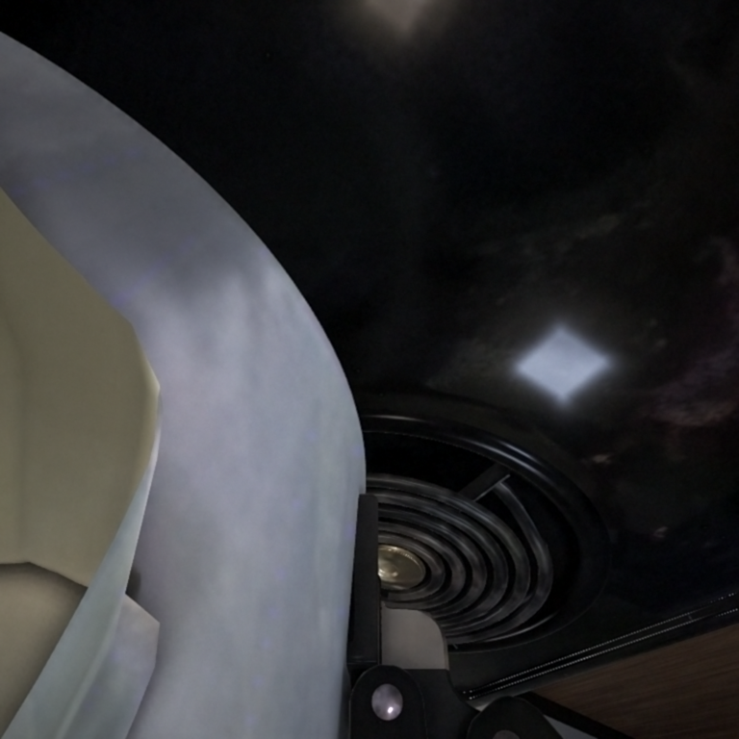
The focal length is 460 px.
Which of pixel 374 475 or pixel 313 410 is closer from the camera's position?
pixel 313 410

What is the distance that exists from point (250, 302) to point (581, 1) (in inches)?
4.54

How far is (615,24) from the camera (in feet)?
0.386

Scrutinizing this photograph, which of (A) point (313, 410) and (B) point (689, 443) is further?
(B) point (689, 443)

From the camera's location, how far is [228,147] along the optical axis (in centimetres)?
15.1

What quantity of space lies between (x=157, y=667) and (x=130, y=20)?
6.56 inches

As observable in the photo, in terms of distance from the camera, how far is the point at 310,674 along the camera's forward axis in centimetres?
6.3

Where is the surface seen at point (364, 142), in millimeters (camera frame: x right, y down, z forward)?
(-2, -71, 144)

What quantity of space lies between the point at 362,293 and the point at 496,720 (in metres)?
0.135

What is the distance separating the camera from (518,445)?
209mm

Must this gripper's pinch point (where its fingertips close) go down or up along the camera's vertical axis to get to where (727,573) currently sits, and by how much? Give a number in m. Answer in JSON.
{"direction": "down", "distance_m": 0.067}

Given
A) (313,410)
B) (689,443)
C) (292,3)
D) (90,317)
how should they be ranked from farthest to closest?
(689,443)
(292,3)
(313,410)
(90,317)

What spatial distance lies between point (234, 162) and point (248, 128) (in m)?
0.012

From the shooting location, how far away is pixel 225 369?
0.219ft

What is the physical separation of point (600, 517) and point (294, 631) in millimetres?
211

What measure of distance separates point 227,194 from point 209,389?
121mm

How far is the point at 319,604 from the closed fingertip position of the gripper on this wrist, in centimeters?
4.6

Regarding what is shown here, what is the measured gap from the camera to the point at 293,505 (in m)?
0.070

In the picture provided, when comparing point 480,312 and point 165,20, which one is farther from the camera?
point 480,312

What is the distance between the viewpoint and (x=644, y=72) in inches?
4.82

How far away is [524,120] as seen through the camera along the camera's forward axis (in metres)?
0.133

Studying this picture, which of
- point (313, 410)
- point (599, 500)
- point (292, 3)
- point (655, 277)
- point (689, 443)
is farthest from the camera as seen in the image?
point (599, 500)

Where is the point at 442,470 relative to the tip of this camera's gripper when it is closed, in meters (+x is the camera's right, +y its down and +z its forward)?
(0.050, 0.020, 0.148)

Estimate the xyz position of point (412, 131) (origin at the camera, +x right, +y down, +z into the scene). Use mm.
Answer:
(13, -72, 140)

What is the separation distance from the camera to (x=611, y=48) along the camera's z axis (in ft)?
0.395

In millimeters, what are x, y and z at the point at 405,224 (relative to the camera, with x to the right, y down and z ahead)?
(12, -49, 157)

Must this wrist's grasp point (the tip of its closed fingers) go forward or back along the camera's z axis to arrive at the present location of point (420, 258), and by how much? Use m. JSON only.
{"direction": "forward", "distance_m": 0.046}
